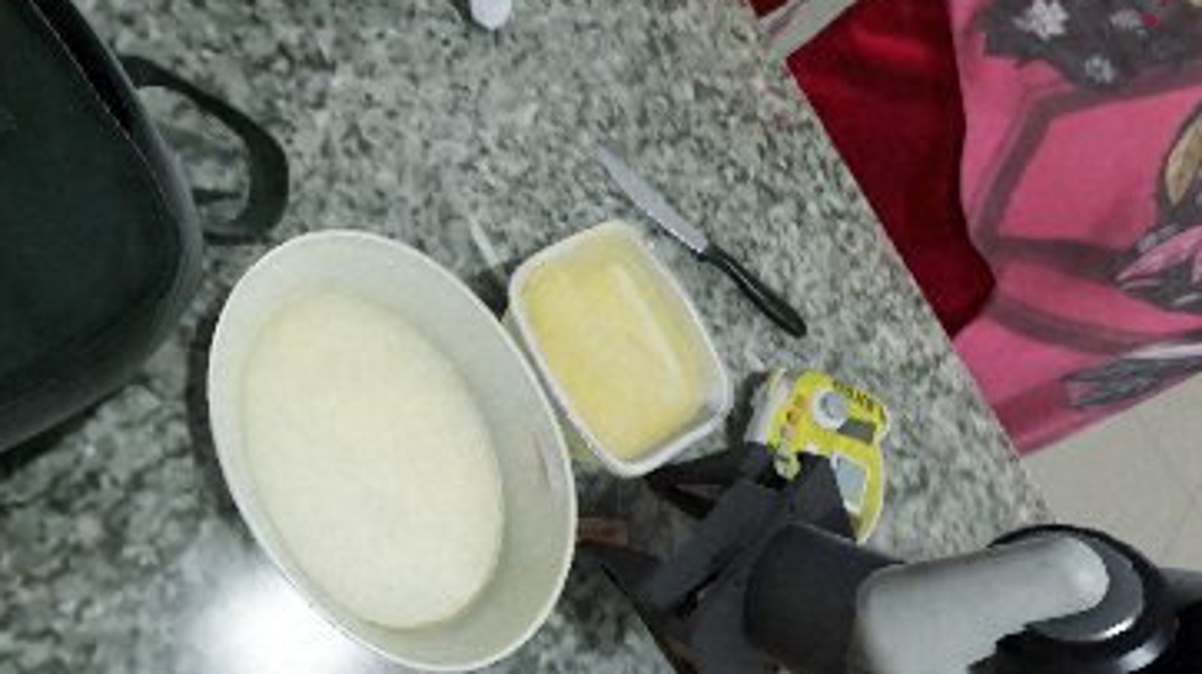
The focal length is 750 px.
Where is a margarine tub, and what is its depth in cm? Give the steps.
Pixel: (665, 383)
Endpoints: (562, 239), (671, 457)
Size in the image = sqrt((671 - 562)^2 + (457 - 239)^2) = 244 px
Real size: about 12.0 cm
Distance from the camera = focal length * real size / size in the image = 750 * 12.0 / 244 = 36.9 cm
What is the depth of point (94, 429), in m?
0.334
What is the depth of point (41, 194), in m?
0.232
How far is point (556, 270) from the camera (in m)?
0.382
